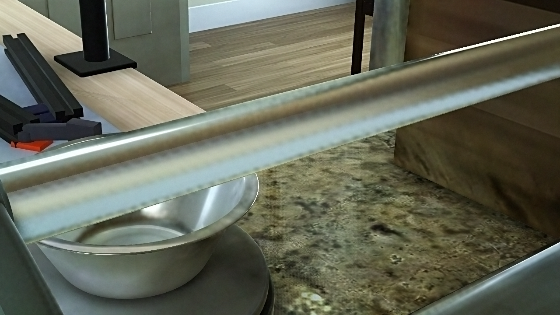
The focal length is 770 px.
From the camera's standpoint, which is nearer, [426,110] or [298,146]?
[298,146]

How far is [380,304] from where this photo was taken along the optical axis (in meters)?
0.447

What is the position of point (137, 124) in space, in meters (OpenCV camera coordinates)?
(-0.164, -0.038, 0.882)

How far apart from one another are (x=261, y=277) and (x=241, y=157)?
25.1 centimetres

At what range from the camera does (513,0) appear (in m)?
0.482

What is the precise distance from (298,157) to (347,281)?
0.289m

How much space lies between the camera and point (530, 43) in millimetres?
238

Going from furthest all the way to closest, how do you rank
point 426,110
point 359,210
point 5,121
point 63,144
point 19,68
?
point 19,68 → point 5,121 → point 359,210 → point 63,144 → point 426,110

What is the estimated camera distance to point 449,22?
523mm

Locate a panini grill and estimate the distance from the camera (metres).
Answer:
(98, 168), 0.157 metres

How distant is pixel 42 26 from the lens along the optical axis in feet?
4.003

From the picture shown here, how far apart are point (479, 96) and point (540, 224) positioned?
31.5 centimetres

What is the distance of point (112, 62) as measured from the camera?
1.054m

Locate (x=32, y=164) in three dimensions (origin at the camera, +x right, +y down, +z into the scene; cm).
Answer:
(-4.9, 0.1, 15.3)

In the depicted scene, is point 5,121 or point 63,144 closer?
point 63,144

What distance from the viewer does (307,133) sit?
187 millimetres

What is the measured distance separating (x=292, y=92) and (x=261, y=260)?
254 millimetres

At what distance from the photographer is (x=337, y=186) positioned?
1.896 ft
